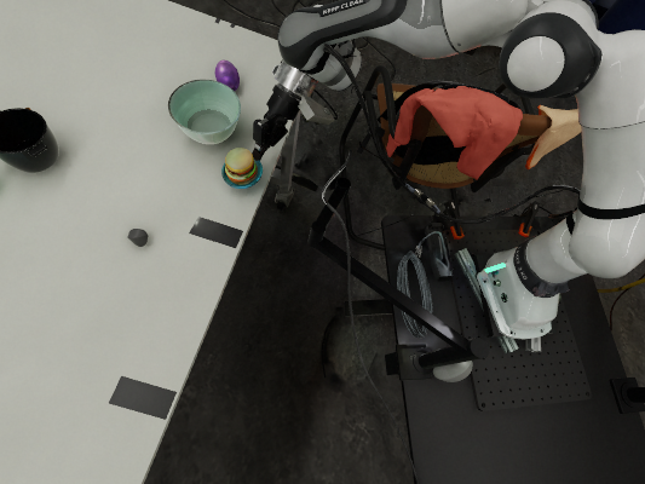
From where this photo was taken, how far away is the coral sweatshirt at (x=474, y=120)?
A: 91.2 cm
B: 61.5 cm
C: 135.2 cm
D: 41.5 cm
A
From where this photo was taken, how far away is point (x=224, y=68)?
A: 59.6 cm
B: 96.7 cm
B
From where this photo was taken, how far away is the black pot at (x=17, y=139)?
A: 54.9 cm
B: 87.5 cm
B
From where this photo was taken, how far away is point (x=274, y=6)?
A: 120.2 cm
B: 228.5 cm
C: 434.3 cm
B
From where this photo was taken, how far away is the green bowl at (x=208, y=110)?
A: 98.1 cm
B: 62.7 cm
A
